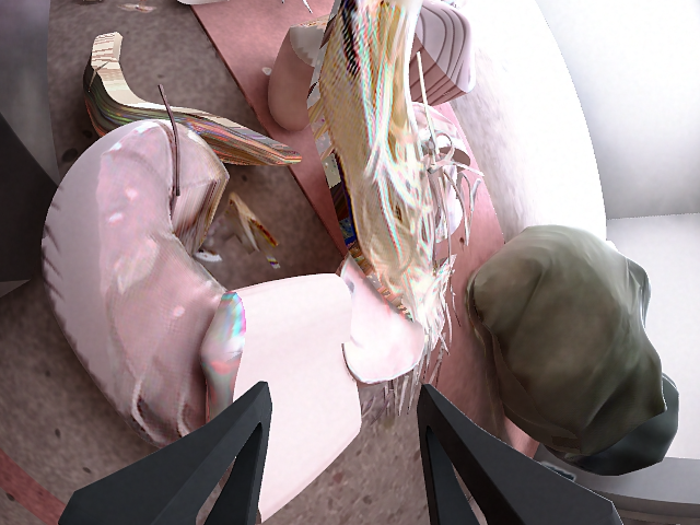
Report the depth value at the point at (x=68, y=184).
The camera sees the point at (x=68, y=184) at a depth of 5.8 inches.
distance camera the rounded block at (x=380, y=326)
Looking through the camera, the rounded block at (x=380, y=326) is about 13.8 inches away.
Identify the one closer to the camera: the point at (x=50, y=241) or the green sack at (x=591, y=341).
In the comparison between the point at (x=50, y=241) and the green sack at (x=591, y=341), the closer to the camera is the point at (x=50, y=241).
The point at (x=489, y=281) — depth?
Measured from the camera, the point at (x=489, y=281) is 23.7 inches away.
